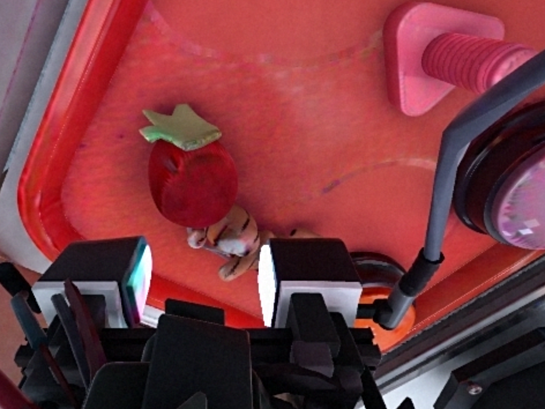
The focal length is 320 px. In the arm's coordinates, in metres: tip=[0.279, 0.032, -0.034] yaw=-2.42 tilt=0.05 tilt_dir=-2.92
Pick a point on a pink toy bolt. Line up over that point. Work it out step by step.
Pink toy bolt: pixel (446, 36)
Spot straight below the gripper: (207, 216)
Gap right in the picture ≈ 0.102 m
Gap up in the picture ≈ 0.071 m
Picture right, in the arm's axes = (cos(yaw), sin(yaw)) = (cos(-2.42), sin(-2.42)) = (-0.751, -0.661)
Picture up, in the arm's axes = (-sin(yaw), cos(yaw)) = (0.661, -0.751)
Move = gap right × picture right + gap up × picture up = 0.102 × (-0.751, -0.661) + 0.071 × (0.661, -0.751) = (-0.030, -0.121) m
Target = tip + move = (0.279, 0.032) + (-0.030, -0.121) = (0.249, -0.089) m
Distance to move = √((-0.030)² + (-0.121)²) = 0.125 m
Already lined up (within 0.02 m)? 0.125 ≥ 0.02, so no
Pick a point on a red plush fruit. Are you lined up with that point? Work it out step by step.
Red plush fruit: pixel (187, 194)
Spot straight below the gripper: (207, 216)
Gap right in the picture ≈ -0.008 m
Gap up in the picture ≈ 0.014 m
Picture right, in the arm's axes = (cos(yaw), sin(yaw)) = (cos(-2.42), sin(-2.42)) = (-0.751, -0.661)
Picture up, in the arm's axes = (-sin(yaw), cos(yaw)) = (0.661, -0.751)
Move = gap right × picture right + gap up × picture up = -0.008 × (-0.751, -0.661) + 0.014 × (0.661, -0.751) = (0.015, -0.005) m
Target = tip + move = (0.279, 0.032) + (0.015, -0.005) = (0.294, 0.027) m
Distance to move = √(0.015² + (-0.005)²) = 0.016 m
Lined up (within 0.02 m)? 0.016 < 0.02, so yes
